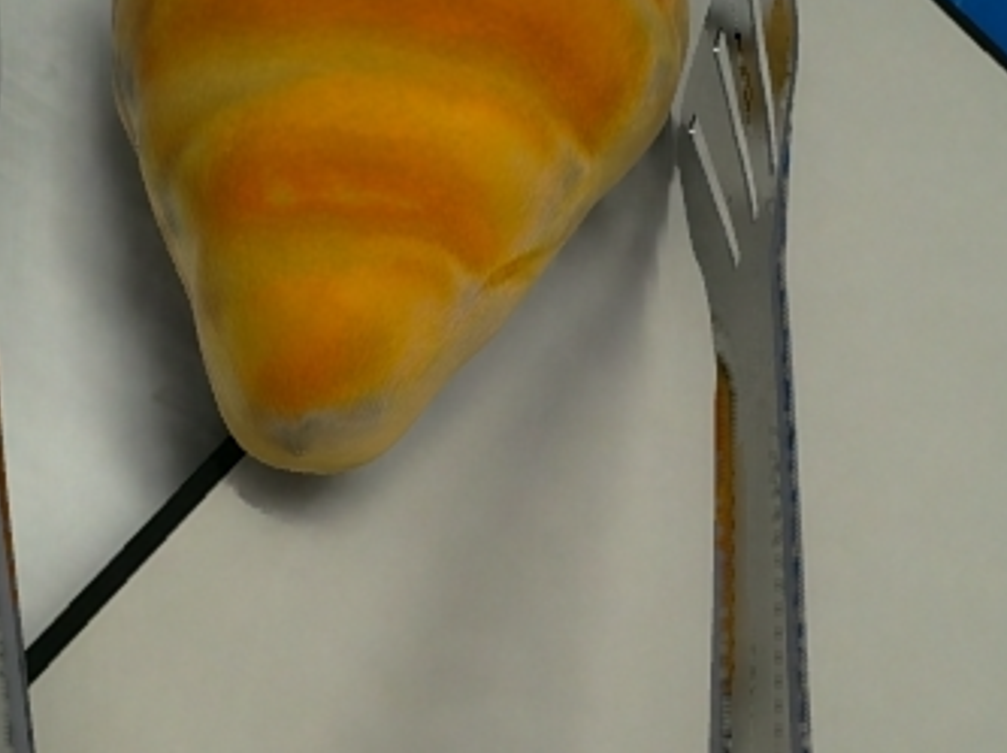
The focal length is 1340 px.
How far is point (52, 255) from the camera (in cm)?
20.4
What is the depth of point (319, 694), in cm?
17.7
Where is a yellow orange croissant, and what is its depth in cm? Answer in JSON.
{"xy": [367, 219], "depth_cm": 16.1}
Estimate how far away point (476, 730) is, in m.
0.185
